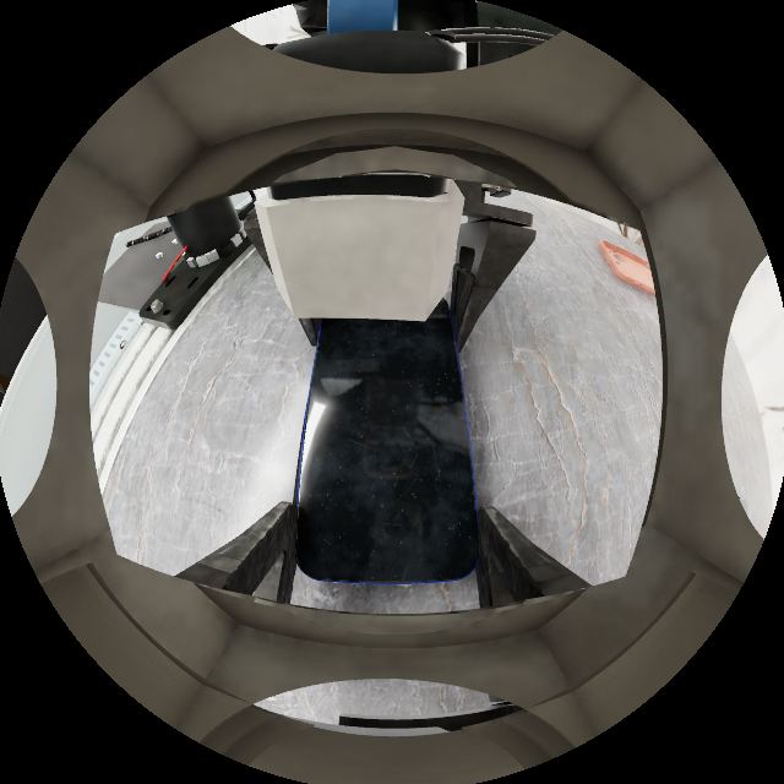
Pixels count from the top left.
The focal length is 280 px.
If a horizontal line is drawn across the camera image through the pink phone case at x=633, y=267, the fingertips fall below it.
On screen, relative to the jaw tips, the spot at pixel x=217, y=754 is lower.
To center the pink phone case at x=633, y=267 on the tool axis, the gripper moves 305 millimeters right and 125 millimeters up.
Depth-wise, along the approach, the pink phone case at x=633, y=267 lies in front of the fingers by 212 millimeters.
